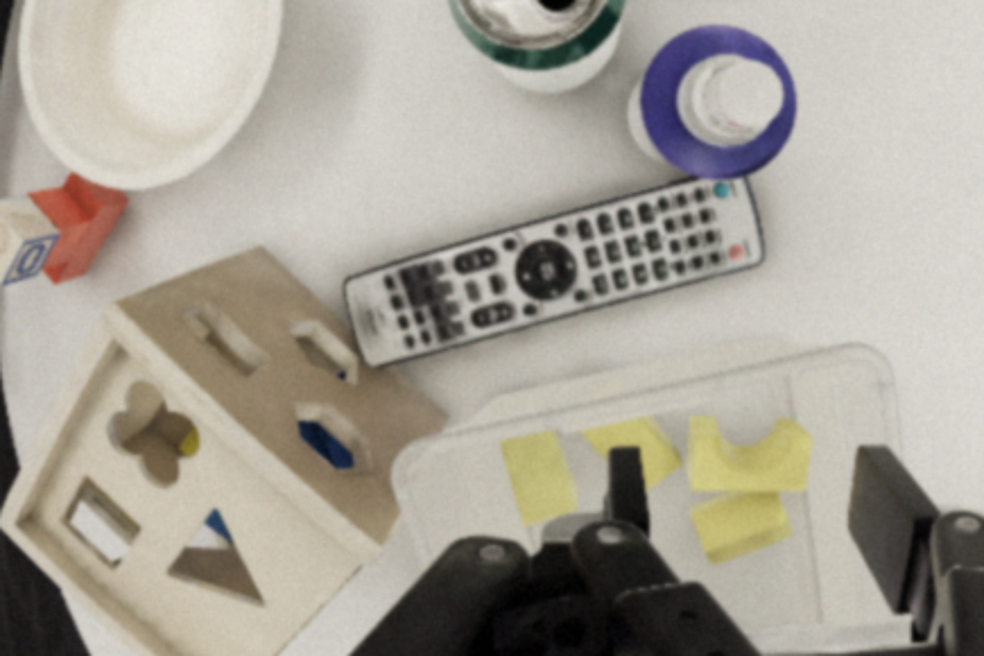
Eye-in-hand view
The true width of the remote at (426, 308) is 4.9 cm.
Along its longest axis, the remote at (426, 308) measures 20.5 cm.
